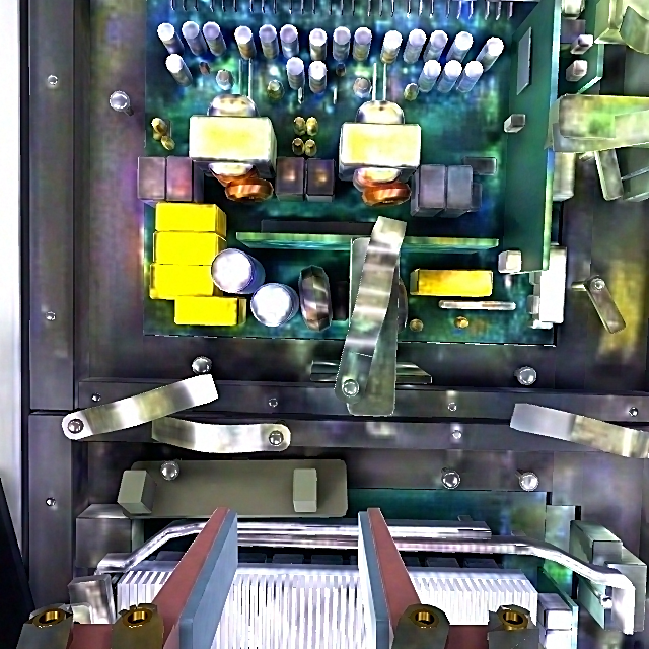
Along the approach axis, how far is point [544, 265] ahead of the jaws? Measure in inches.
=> 1.4 inches.
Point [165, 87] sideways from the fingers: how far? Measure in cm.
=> Left: 6.7 centimetres.
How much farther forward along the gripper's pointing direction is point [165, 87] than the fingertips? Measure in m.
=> 0.075 metres.
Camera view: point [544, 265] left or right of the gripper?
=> Right.
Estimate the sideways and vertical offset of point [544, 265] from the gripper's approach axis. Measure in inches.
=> Right: 3.9 inches, up: 3.8 inches.
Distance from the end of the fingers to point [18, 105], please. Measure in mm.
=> 220 millimetres.
